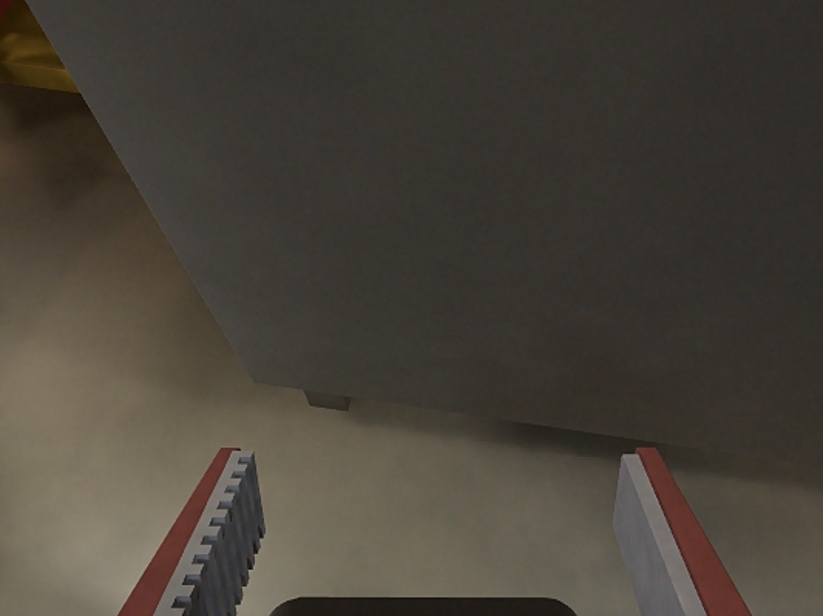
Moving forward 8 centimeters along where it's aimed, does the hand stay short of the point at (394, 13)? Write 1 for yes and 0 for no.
1
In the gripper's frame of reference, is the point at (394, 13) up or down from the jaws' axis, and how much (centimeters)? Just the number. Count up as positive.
+8.5
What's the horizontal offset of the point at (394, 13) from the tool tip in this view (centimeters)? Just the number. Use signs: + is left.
+1.6
